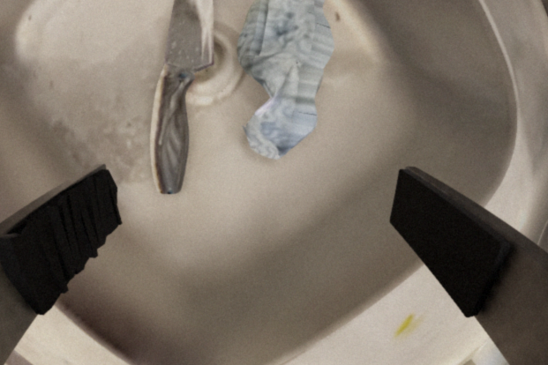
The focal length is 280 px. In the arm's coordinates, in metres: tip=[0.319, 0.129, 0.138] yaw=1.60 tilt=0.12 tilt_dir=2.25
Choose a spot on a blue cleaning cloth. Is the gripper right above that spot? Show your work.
Blue cleaning cloth: pixel (276, 24)
Going straight down, the gripper lands at: (237, 132)
Offset right in the image: about 0.030 m
Offset up in the image: about 0.099 m
Image right, in the arm's axes = (cos(yaw), sin(yaw)) = (cos(1.60), sin(1.60)) = (-0.029, 1.000)
Image up, in the arm's axes = (-sin(yaw), cos(yaw)) = (-1.000, -0.029)
Move = offset right * image right + offset up * image up = 0.030 * (-0.029, 1.000) + 0.099 * (-1.000, -0.029) = (-0.100, 0.027) m
New position = tip + move = (0.319, 0.129) + (-0.100, 0.027) = (0.219, 0.156) m
Length of the move = sqrt((-0.100)^2 + 0.027^2) = 0.104 m
Lined up (within 0.02 m)? 0.104 >= 0.02, so no
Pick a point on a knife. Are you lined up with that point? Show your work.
Knife: pixel (187, 28)
Going straight down, the gripper lands at: (237, 132)
Offset right in the image: about -0.051 m
Offset up in the image: about 0.109 m
Image right, in the arm's axes = (cos(yaw), sin(yaw)) = (cos(1.60), sin(1.60)) = (-0.029, 1.000)
Image up, in the arm's axes = (-sin(yaw), cos(yaw)) = (-1.000, -0.029)
Move = offset right * image right + offset up * image up = -0.051 * (-0.029, 1.000) + 0.109 * (-1.000, -0.029) = (-0.108, -0.054) m
New position = tip + move = (0.319, 0.129) + (-0.108, -0.054) = (0.211, 0.075) m
Length of the move = sqrt((-0.108)^2 + (-0.054)^2) = 0.121 m
Lined up (within 0.02 m)? 0.121 >= 0.02, so no
